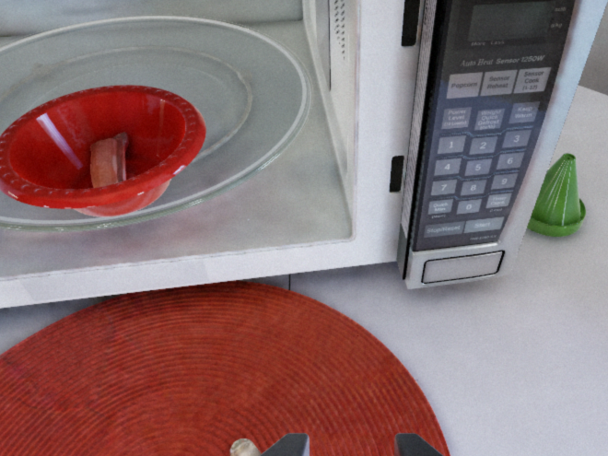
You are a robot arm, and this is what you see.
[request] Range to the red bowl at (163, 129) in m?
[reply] 0.438 m
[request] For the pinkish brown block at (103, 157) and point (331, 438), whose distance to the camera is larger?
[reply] The pinkish brown block at (103, 157)
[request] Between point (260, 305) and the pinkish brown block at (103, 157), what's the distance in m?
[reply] 0.170 m
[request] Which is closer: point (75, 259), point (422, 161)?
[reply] Point (422, 161)
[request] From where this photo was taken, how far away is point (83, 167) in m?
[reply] 0.444 m
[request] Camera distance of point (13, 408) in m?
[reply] 0.377 m
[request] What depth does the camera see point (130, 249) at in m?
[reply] 0.410 m
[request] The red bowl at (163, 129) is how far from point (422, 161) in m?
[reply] 0.227 m
